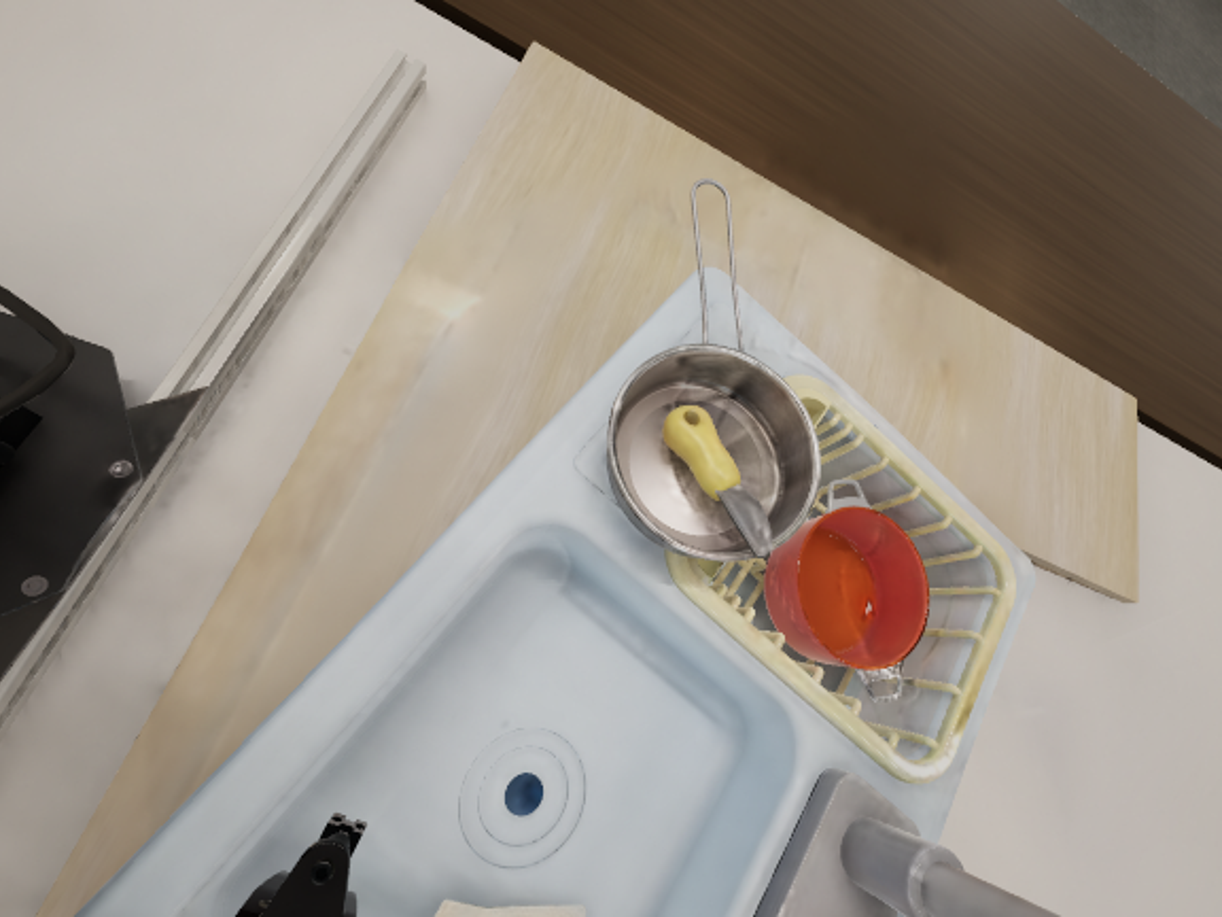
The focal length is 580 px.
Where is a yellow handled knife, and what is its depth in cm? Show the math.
Position in the image: (707, 451)
Opposite edges: (672, 410), (772, 537)
Size in the image = √((772 − 672)² + (537 − 410)²) = 162 px
Actual size ≈ 7.1 cm
Depth = focal length × actual size ÷ size in the image = 580 × 7.1 ÷ 162 = 25.4 cm
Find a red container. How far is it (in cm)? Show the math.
Position in the image: (868, 625)
Opposite edges: (807, 657), (909, 537)
Size in the image = √((909 − 807)² + (657 − 537)²) = 157 px
Actual size ≈ 9.0 cm
Depth = focal length × actual size ÷ size in the image = 580 × 9.0 ÷ 157 = 33.2 cm
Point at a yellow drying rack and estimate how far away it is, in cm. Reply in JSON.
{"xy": [822, 701], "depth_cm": 26.8}
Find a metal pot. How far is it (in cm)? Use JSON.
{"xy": [762, 429], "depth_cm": 29.8}
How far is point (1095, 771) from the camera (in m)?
0.449
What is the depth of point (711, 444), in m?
0.258
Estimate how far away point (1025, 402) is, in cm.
51.7
